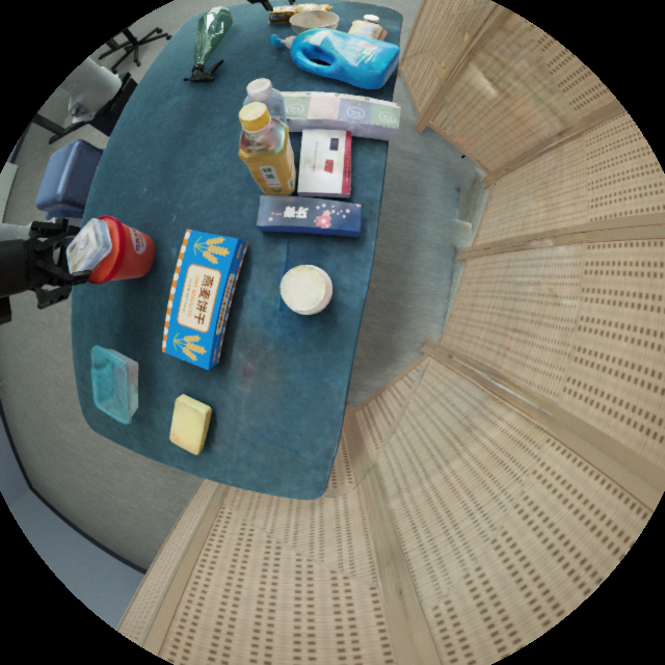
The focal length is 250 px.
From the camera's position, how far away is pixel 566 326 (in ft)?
1.398

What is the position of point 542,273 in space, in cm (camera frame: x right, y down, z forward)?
(60.5, -16.9, 54.0)

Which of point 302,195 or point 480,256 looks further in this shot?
point 480,256

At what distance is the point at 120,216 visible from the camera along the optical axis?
14.56 inches

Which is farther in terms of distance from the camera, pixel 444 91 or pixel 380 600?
pixel 444 91

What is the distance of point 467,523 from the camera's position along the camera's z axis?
1.148ft

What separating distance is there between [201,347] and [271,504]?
0.489 metres

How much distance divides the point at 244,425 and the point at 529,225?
1.013 m

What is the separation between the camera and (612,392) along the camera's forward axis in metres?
0.259

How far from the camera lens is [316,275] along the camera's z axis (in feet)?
0.957

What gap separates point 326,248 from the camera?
39.8cm

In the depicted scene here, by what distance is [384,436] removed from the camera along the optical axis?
2.616 feet

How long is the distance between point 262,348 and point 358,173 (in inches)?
13.71

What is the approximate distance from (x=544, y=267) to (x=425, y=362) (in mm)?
630

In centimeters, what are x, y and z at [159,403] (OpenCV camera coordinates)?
(-35.9, 14.8, 42.9)

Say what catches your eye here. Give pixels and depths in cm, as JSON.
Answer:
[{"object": "dark blue box", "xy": [321, 217], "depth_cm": 35.6}, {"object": "blue detergent bottle", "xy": [350, 62], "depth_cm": 28.4}, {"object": "yellow drink bottle", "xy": [278, 166], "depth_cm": 27.2}, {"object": "blue cookie box", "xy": [210, 270], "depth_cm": 35.1}]

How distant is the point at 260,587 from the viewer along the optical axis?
0.305m
